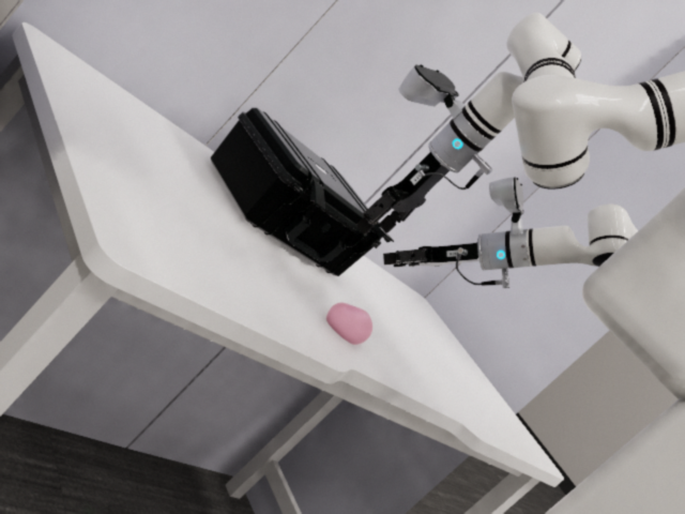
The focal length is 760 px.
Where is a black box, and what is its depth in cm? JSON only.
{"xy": [322, 232], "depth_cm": 130.1}
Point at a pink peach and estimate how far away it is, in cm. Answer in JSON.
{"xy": [358, 326], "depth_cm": 113.4}
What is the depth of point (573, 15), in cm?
162.9
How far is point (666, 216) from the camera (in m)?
0.891
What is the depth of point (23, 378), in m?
0.827
